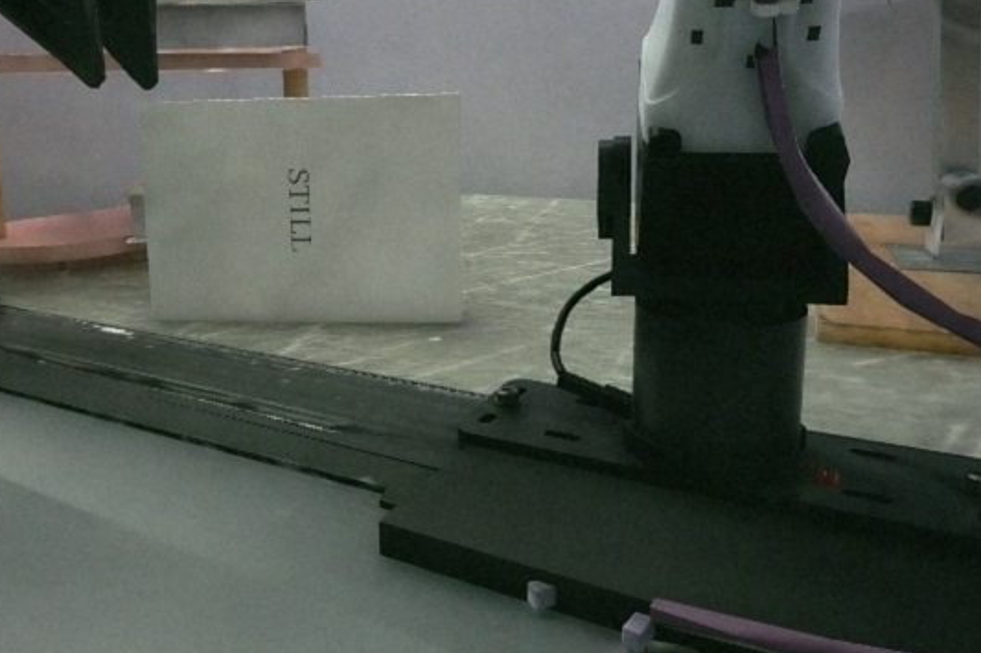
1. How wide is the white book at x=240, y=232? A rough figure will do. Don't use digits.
Sixteen centimetres.
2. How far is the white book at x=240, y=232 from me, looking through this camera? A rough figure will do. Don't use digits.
Fifty-nine centimetres.
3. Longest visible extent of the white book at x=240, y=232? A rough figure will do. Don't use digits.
Twenty-two centimetres.
